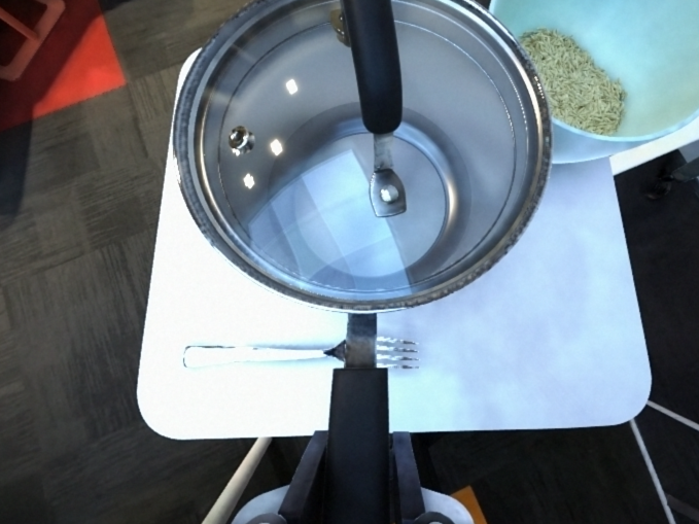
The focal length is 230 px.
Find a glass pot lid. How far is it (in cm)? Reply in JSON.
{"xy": [384, 107], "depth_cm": 6.3}
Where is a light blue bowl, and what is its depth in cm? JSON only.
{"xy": [630, 15], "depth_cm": 17.8}
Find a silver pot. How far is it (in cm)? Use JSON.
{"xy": [354, 462], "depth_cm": 7.8}
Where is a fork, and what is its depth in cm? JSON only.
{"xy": [231, 354], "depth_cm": 18.9}
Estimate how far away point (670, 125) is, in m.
0.148
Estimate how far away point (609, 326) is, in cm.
19.7
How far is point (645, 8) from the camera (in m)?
0.171
